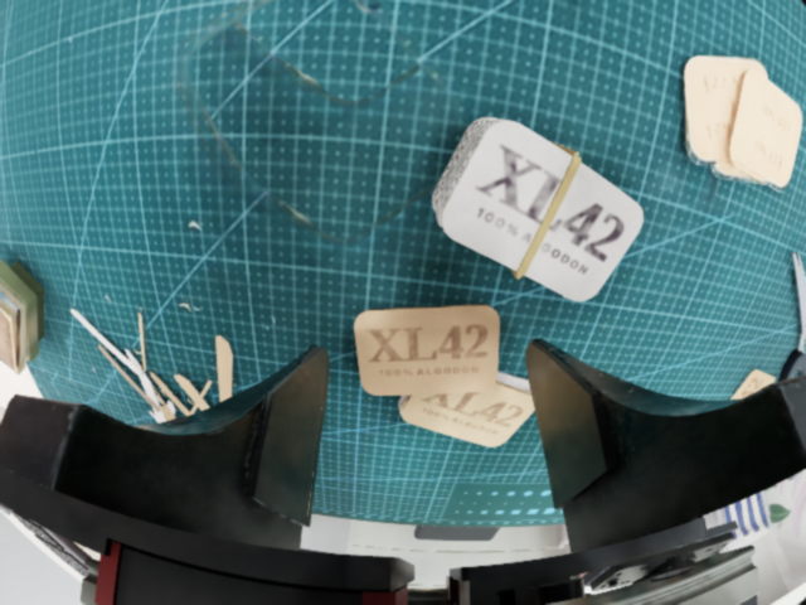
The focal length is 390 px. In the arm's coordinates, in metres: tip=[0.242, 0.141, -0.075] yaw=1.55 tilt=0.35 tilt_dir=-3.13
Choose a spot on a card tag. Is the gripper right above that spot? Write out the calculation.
Card tag: pixel (767, 161)
Going straight down, the gripper lands at: (424, 322)
Gap right in the image ≈ 0.154 m
Gap up in the image ≈ 0.075 m
Image right, in the arm's axes = (cos(yaw), sin(yaw)) = (cos(1.55), sin(1.55)) = (0.021, 1.000)
Image up, in the arm's axes = (-sin(yaw), cos(yaw)) = (-1.000, 0.021)
Move = gap right × image right + gap up × image up = 0.154 × (0.021, 1.000) + 0.075 × (-1.000, 0.021) = (-0.072, 0.156) m
Target = tip + move = (0.242, 0.141) + (-0.072, 0.156) = (0.170, 0.297) m
Distance to move = √((-0.072)² + 0.156²) = 0.172 m
Lined up (within 0.02 m)? 0.172 ≥ 0.02, so no
